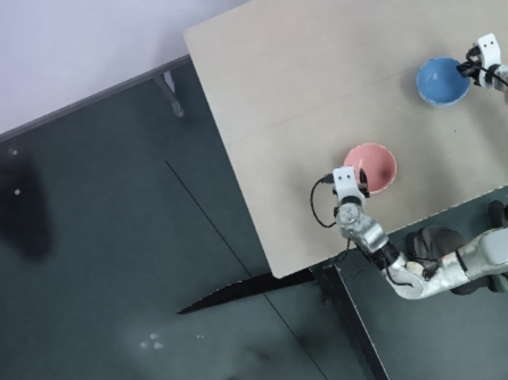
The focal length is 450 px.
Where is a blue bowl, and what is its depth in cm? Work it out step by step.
Pixel: (434, 79)
Edge pixels: (429, 60), (454, 102)
Apparent span = √((454 − 429)² + (102 − 60)²) = 49 px
True span ≈ 12.8 cm
Distance = focal length × true span ÷ apparent span = 450 × 12.8 ÷ 49 = 117.6 cm
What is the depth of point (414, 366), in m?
1.81
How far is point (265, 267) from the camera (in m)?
1.97
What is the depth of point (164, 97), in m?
2.19
